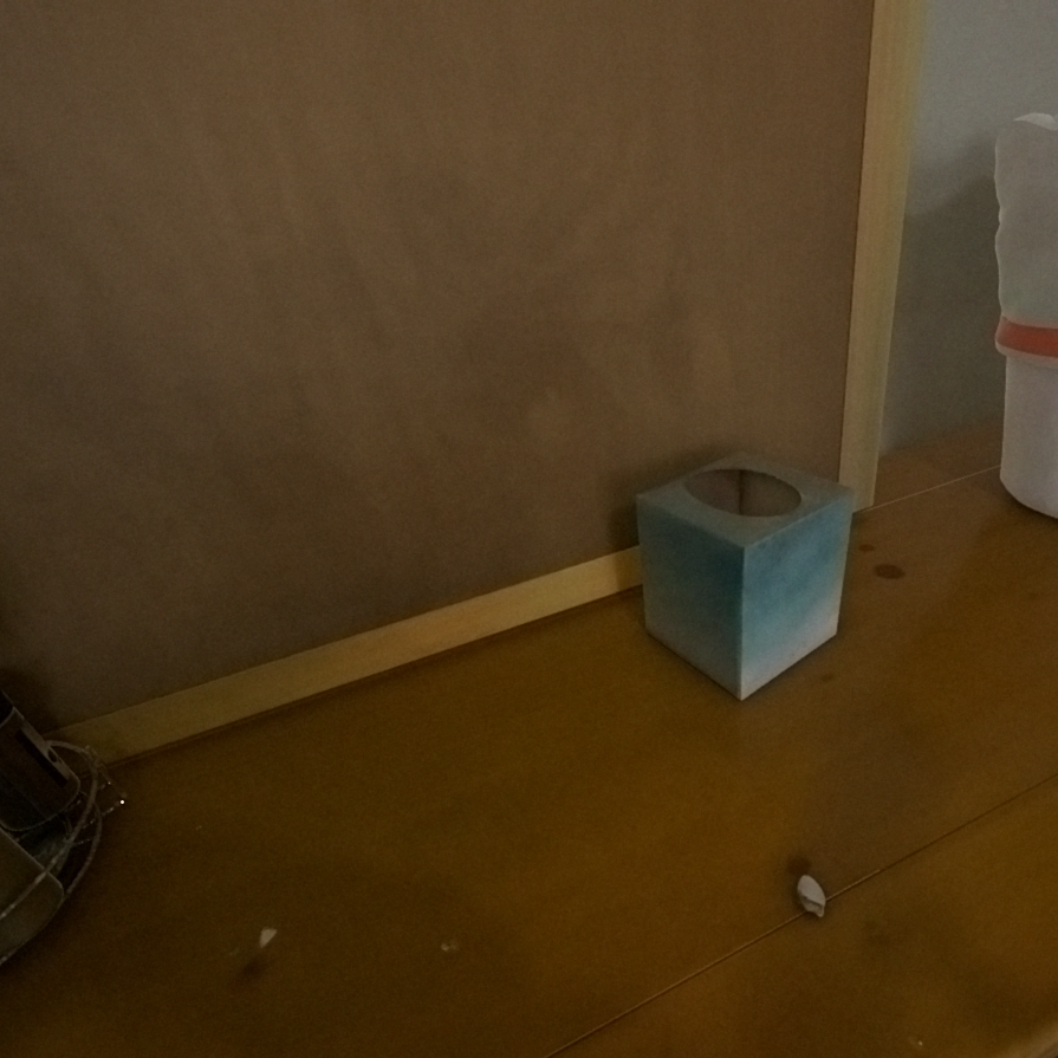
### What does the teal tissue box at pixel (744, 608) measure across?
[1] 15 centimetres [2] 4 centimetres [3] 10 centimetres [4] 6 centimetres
1

